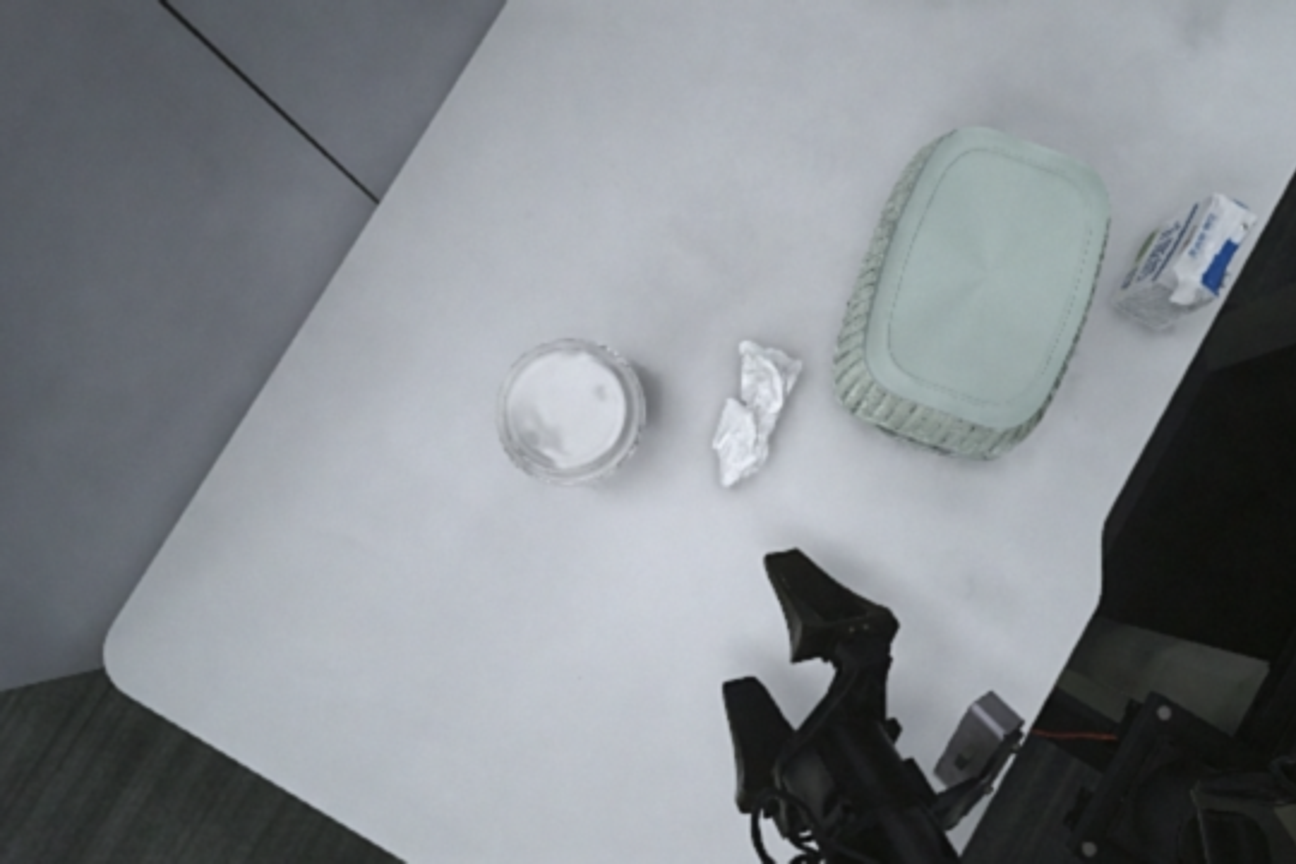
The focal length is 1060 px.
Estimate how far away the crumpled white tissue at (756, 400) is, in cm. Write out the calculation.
True size ≈ 10.0 cm
Edge pixels: (730, 484), (772, 349)
Size in the image = √((772 - 730)² + (484 - 349)²) = 141 px
Depth = focal length × true size / size in the image = 1060 × 10.0 / 141 = 75.2 cm
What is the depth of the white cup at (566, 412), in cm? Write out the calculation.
True size ≈ 9.2 cm
Edge pixels: (494, 412), (645, 412)
Size in the image = 645 - 494 = 151 px
Depth = focal length × true size / size in the image = 1060 × 9.2 / 151 = 64.6 cm
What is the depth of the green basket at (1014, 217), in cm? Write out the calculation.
True size ≈ 21.4 cm
Edge pixels: (916, 447), (1028, 141)
Size in the image = √((1028 - 916)² + (447 - 141)²) = 326 px
Depth = focal length × true size / size in the image = 1060 × 21.4 / 326 = 69.6 cm
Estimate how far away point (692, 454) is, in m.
0.77
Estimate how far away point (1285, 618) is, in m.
0.83
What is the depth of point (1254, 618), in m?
0.88
